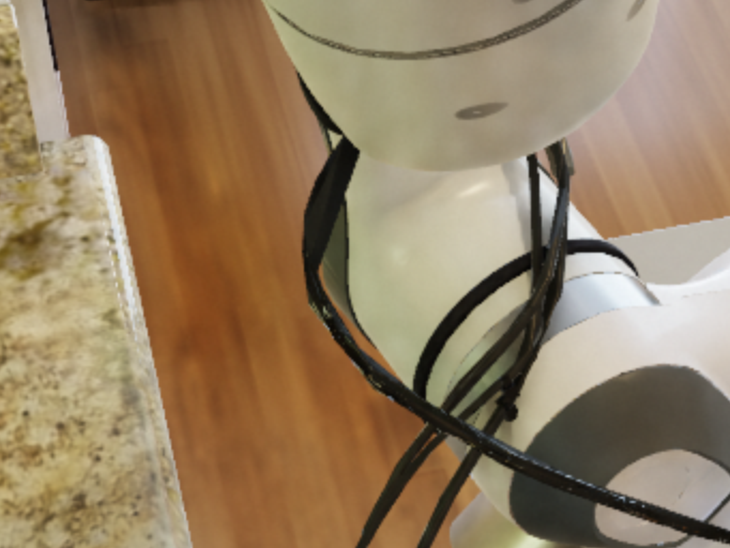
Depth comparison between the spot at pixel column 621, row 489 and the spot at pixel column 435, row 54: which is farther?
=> spot at pixel column 621, row 489
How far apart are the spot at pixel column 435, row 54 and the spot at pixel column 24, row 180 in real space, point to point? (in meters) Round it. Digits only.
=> 0.55
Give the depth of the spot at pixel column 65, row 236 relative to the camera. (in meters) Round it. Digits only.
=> 0.97
